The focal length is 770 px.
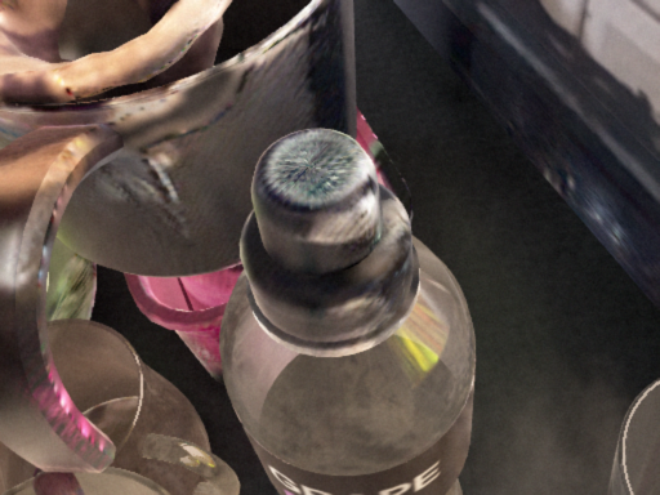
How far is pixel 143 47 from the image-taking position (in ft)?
0.636

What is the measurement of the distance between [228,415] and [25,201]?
0.752 ft

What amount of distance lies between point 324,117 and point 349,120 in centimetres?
2.8

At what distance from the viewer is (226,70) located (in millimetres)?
193

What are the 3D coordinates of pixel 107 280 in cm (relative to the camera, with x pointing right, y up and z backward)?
(-12.4, -1.8, -43.0)

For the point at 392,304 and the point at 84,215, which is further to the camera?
the point at 84,215

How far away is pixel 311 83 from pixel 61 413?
113 mm

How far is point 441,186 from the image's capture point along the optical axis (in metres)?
0.441

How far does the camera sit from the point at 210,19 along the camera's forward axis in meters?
0.204

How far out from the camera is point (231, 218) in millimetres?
243

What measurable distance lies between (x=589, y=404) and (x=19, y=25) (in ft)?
0.927

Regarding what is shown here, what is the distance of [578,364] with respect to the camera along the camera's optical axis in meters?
0.366

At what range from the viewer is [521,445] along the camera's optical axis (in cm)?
34.6

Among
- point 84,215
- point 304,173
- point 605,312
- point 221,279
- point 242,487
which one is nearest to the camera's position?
point 304,173

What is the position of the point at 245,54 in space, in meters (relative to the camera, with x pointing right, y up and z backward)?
(-0.021, 0.048, -0.193)

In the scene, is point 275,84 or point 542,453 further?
point 542,453

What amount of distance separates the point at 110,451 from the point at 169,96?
9.6 centimetres

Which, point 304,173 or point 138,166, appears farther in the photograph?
point 138,166

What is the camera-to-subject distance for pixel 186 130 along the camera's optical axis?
0.675 ft

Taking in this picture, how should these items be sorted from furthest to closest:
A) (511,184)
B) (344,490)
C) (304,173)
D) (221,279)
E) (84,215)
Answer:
(511,184) > (221,279) > (84,215) > (344,490) > (304,173)

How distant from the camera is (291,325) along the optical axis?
162mm

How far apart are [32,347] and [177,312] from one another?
0.146 metres

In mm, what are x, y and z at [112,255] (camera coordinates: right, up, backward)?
(-72, -3, -257)
